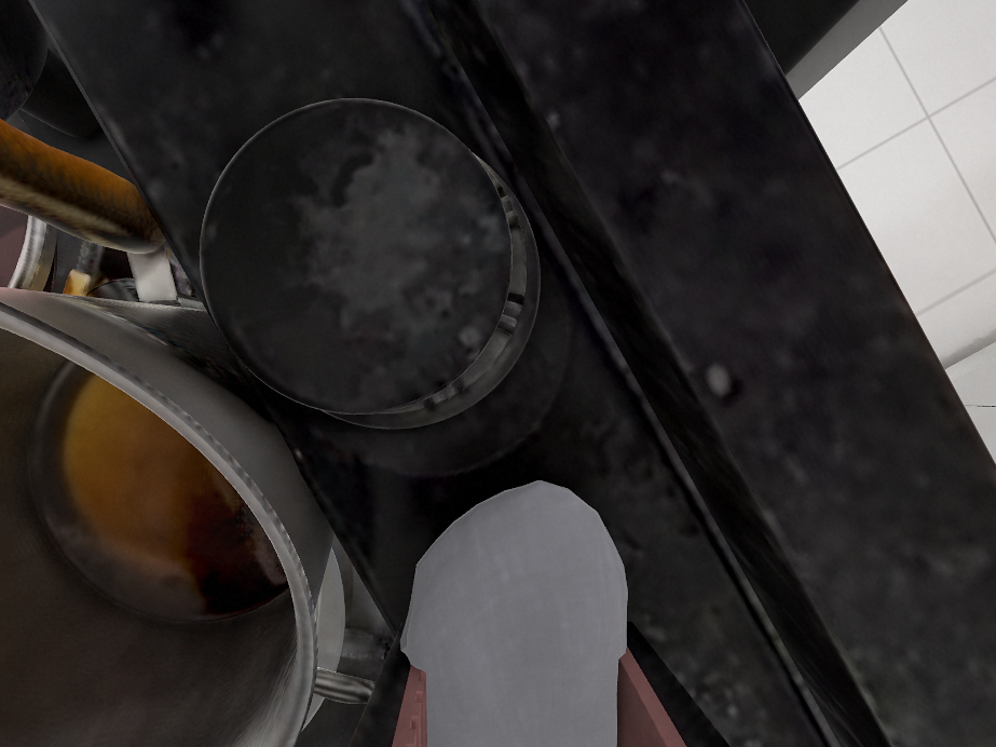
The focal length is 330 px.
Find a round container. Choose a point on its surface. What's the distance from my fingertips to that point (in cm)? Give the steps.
Where the fingertips would meet: pixel (517, 671), depth ≈ 6.9 cm
Round container: pixel (339, 295), depth ≈ 7.1 cm
Forward = object depth - fingertip depth = 7.1 - 6.9 = 0.2 cm
Right of the fingertips ≈ -3.9 cm
Down from the fingertips ≈ -8.1 cm
Total distance = sqrt(forward^2 + right^2 + down^2) = sqrt(0.2^2 + (-3.9)^2 + (-8.1)^2) = 9.0 cm
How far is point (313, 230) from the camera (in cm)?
7.1
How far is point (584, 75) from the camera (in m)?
0.07
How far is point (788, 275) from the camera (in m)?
0.07
